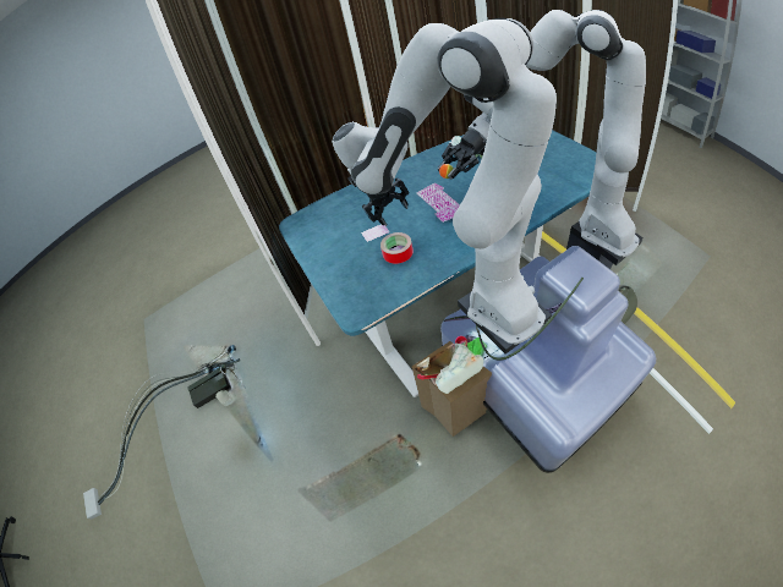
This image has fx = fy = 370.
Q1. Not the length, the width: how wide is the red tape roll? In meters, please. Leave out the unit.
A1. 0.10

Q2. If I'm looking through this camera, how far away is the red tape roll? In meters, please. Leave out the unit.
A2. 1.20

